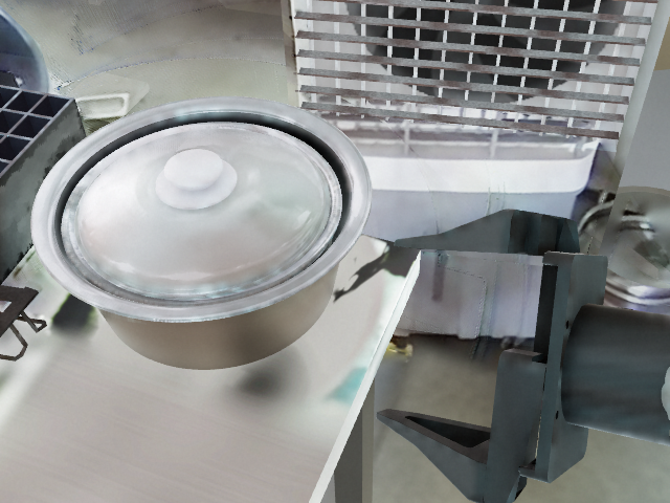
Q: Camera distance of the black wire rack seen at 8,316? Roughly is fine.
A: 66 centimetres
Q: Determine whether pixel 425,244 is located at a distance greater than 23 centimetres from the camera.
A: yep
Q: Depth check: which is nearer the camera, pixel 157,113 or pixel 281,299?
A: pixel 281,299
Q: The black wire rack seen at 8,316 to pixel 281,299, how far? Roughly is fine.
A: 25 centimetres
